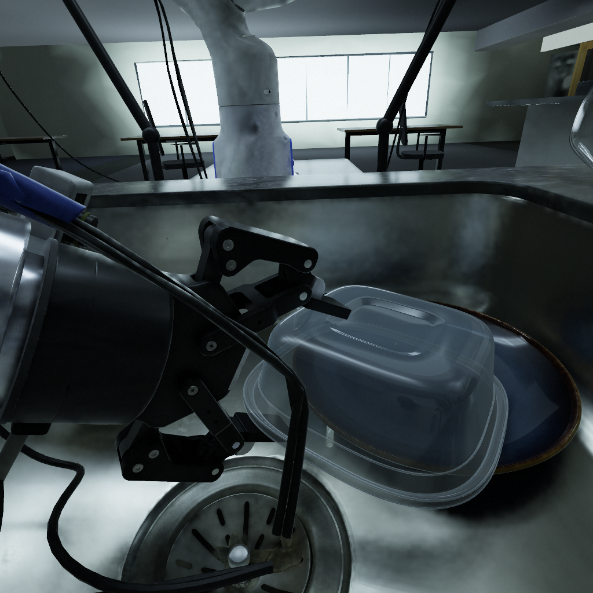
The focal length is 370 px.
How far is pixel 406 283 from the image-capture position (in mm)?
443

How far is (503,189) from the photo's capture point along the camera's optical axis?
0.379 meters

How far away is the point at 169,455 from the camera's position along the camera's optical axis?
8.19 inches

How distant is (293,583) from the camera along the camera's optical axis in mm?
206

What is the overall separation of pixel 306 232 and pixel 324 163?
4.068ft

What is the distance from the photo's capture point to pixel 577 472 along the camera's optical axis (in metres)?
0.241

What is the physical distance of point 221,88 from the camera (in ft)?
2.066

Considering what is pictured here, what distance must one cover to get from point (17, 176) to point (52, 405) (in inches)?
4.09

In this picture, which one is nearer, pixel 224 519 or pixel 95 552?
pixel 95 552

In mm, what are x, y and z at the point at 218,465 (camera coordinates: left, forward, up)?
(46, 221, -100)

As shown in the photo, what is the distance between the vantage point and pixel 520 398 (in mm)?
289

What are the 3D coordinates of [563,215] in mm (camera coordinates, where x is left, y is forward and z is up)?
(-224, 313, 68)

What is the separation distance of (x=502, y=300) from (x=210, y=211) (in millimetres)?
328

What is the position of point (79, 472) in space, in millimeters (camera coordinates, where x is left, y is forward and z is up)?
(123, 212, -100)

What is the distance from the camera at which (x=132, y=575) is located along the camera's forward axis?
0.204m

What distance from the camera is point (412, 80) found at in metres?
0.799

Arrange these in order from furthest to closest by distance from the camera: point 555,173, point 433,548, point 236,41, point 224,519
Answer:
point 236,41 → point 555,173 → point 224,519 → point 433,548

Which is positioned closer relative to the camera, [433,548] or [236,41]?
[433,548]

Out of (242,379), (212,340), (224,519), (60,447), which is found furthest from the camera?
(242,379)

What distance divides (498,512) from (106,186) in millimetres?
472

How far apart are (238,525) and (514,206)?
0.373 metres

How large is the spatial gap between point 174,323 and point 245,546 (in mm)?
142

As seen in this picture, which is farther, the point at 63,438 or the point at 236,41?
the point at 236,41
